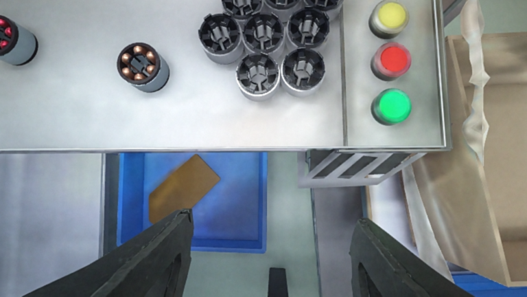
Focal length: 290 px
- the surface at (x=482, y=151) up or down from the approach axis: down
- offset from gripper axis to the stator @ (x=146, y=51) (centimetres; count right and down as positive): [-11.3, -2.2]
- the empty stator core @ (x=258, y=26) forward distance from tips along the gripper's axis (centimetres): 18.2
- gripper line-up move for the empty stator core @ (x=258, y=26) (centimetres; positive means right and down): [-1.9, -4.1]
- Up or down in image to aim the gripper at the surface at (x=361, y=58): up
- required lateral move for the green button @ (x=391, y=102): right
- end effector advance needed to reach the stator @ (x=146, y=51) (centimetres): 17.2
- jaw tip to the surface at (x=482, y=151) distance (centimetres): 21.0
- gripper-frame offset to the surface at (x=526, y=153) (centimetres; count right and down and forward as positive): [31.4, 11.4, 26.4]
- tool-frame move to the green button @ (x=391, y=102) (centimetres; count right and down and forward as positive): [9.0, 1.1, 15.5]
